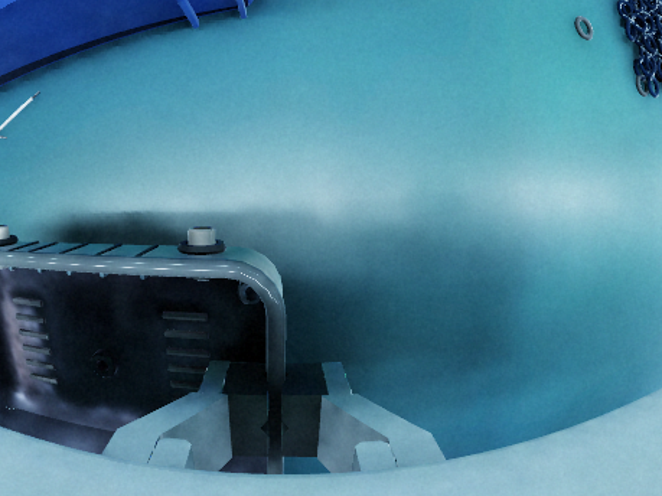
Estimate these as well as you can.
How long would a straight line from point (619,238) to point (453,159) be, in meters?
Approximately 0.099 m
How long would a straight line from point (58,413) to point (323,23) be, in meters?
Approximately 0.155 m
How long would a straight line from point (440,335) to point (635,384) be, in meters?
Approximately 0.156 m
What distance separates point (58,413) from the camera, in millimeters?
Approximately 86 mm
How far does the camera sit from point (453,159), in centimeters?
Approximately 11.9 cm
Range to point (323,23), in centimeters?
Approximately 10.5 cm
